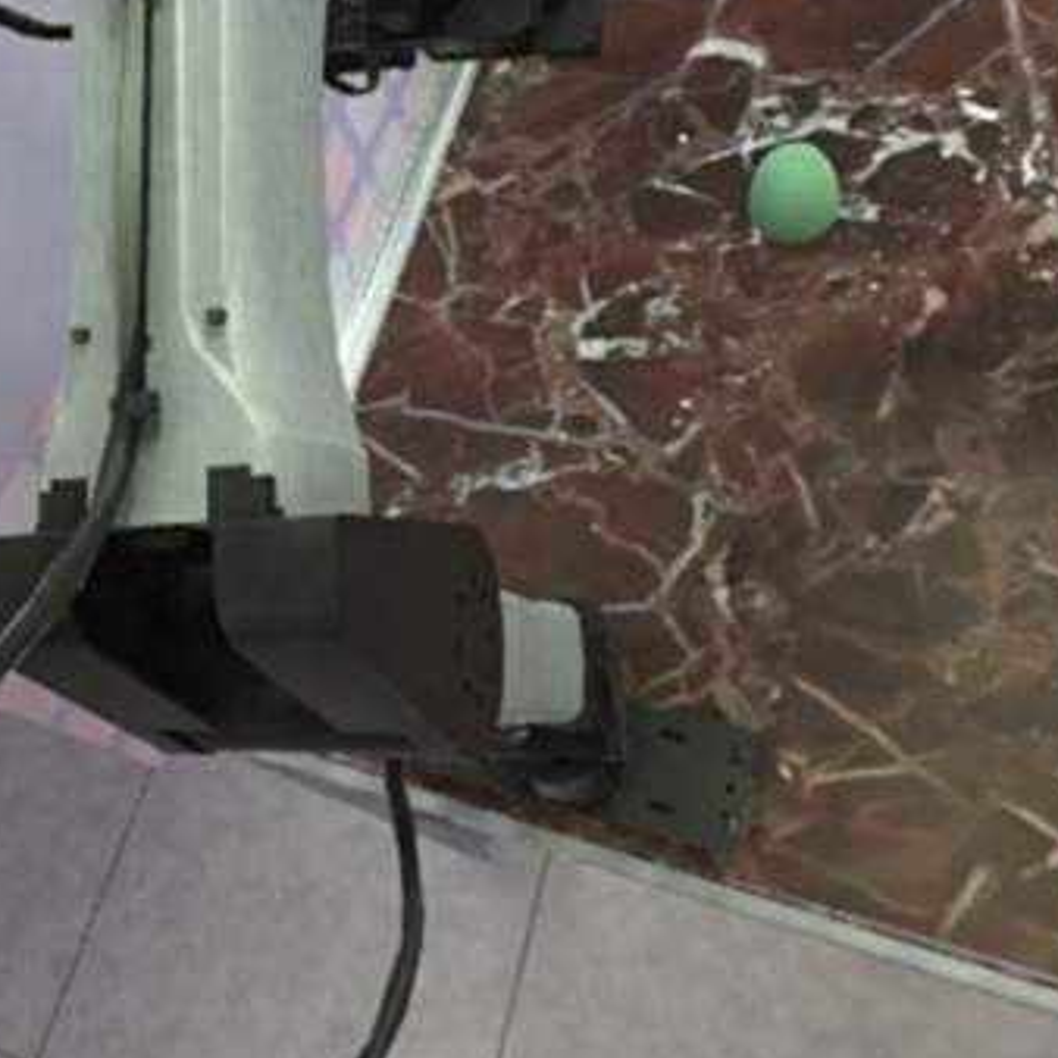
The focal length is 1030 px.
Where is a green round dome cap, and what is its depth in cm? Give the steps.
Pixel: (777, 195)
Endpoints: (793, 144), (793, 240)
Apparent size = 240 − 144 = 96 px
Physical size ≈ 6.6 cm
Depth = focal length × physical size ÷ apparent size = 1030 × 6.6 ÷ 96 = 70.8 cm
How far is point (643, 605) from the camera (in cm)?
64.3
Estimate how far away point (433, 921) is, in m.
1.304
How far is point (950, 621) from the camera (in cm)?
58.0
